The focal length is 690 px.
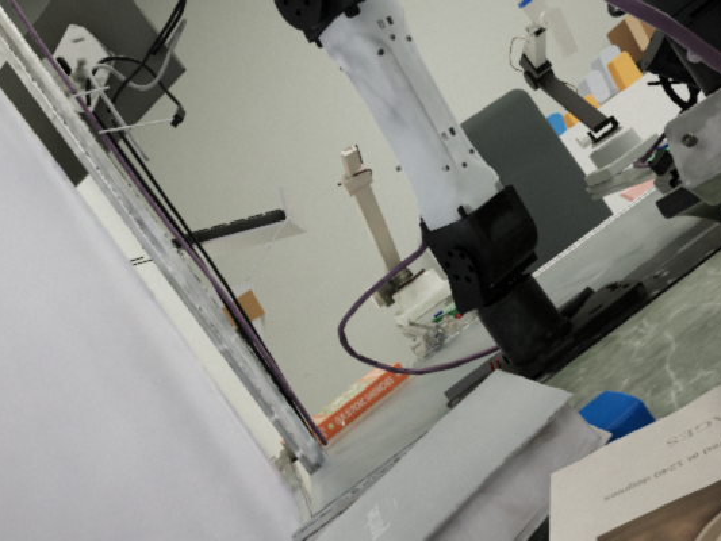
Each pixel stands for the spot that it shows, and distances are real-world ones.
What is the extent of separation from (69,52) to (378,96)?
1.883ft

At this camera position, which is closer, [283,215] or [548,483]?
[548,483]

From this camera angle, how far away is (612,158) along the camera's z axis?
4.609ft

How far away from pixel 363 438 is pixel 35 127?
658 mm

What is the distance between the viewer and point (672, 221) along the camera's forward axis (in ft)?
2.664

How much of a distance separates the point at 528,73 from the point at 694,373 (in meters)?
1.270

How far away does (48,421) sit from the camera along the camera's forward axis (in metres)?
0.348

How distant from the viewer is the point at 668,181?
0.693 metres

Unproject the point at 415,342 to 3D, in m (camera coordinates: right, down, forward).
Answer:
(0.087, 0.114, 1.091)

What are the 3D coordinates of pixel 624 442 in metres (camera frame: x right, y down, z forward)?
(0.111, 0.072, 0.290)

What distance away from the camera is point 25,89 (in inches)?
39.59

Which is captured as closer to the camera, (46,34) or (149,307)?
(149,307)

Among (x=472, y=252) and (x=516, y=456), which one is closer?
(x=516, y=456)

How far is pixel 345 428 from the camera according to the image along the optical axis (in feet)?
3.262

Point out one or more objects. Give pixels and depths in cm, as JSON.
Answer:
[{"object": "long black bar", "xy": [234, 229], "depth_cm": 91.4}]

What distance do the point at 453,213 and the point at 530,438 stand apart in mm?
271

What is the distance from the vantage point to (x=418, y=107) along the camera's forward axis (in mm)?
571

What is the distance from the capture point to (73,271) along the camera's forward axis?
566mm
